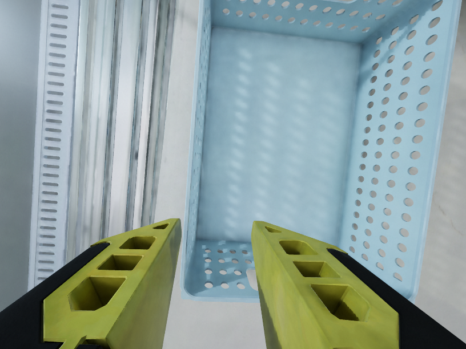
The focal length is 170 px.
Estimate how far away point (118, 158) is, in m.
0.22
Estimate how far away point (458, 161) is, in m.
0.24
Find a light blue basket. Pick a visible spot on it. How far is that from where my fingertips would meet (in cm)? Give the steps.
Where the fingertips would meet: pixel (215, 224), depth ≈ 9.8 cm
Light blue basket: pixel (308, 93), depth ≈ 22.2 cm
Forward = object depth − fingertip depth = 22.2 − 9.8 = 12.4 cm
Right of the fingertips ≈ 12.1 cm
Down from the fingertips ≈ -12.4 cm
Straight-line distance = √(forward² + right² + down²) = √(12.4² + 12.1² + (-12.4)²) = 21.3 cm
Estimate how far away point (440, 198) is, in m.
0.24
